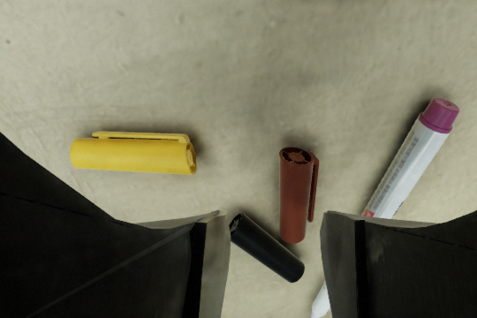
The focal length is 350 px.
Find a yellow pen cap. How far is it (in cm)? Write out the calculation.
Position in the image: (155, 158)
Opposite edges: (70, 148), (195, 154)
Span in pixels = sqrt((195 - 70)**2 + (154 - 148)**2) = 125 px
True span ~ 4.1 cm
Distance from the camera = focal length * true span / span in pixels = 350 * 4.1 / 125 = 11.5 cm
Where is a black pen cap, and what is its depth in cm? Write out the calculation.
Position in the image: (268, 253)
Opposite edges: (230, 222), (300, 279)
Span in pixels = sqrt((300 - 230)**2 + (279 - 222)**2) = 90 px
True span ~ 4.1 cm
Distance from the camera = focal length * true span / span in pixels = 350 * 4.1 / 90 = 15.9 cm
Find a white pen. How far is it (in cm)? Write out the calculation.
Position in the image: (426, 146)
Opposite edges: (397, 153), (425, 169)
Span in pixels = sqrt((425 - 397)**2 + (169 - 153)**2) = 32 px
True span ~ 1.0 cm
Distance from the camera = focal length * true span / span in pixels = 350 * 1.0 / 32 = 10.9 cm
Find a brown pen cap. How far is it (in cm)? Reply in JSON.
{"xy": [300, 201], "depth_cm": 12.8}
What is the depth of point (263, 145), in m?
0.128
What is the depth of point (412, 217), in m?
0.147
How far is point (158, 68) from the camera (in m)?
0.112
